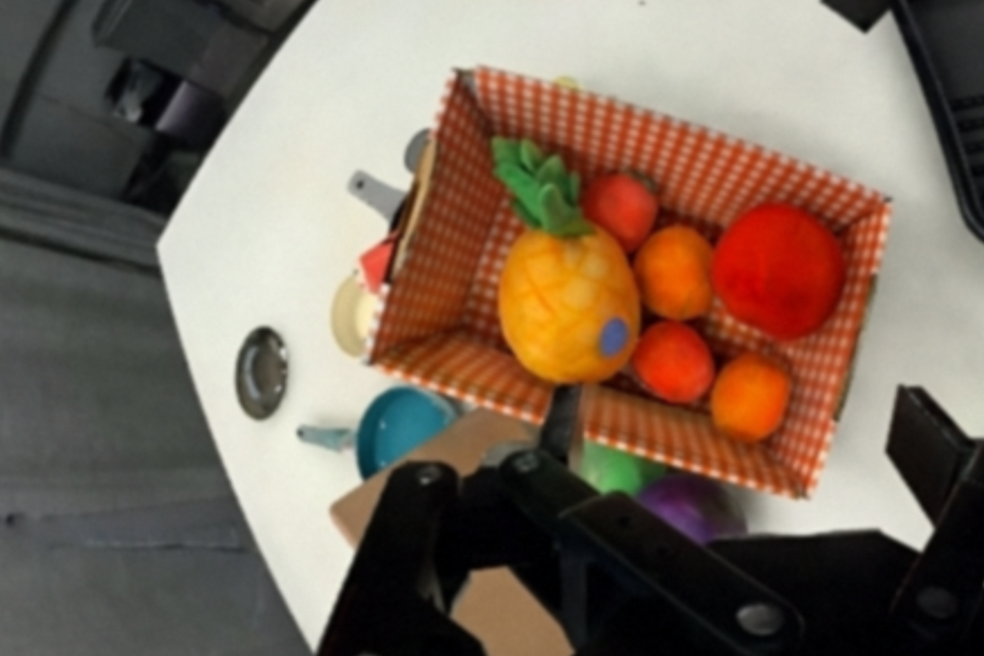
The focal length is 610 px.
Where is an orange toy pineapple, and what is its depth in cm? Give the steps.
Pixel: (582, 322)
Edges: (498, 285), (625, 256)
Apparent size = sqrt((625 - 498)^2 + (285 - 256)^2) = 130 px
True size: about 7.4 cm
Distance from the camera = focal length * true size / apparent size = 610 * 7.4 / 130 = 34.7 cm
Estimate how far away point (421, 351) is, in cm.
34.6
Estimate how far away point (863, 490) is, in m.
0.364
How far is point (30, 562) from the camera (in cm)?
68.7
